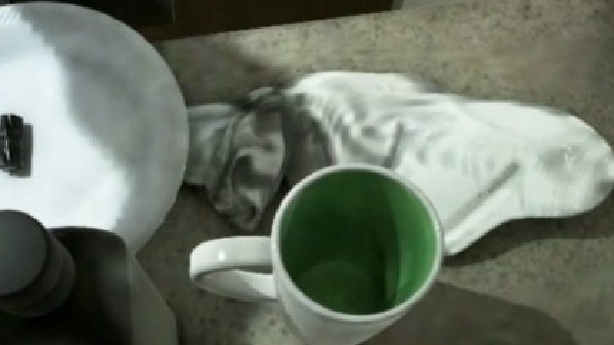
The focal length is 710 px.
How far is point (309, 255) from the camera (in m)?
0.467
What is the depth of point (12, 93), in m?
0.512
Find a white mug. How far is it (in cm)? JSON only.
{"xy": [365, 264], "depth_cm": 47.1}
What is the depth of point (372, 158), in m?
0.481
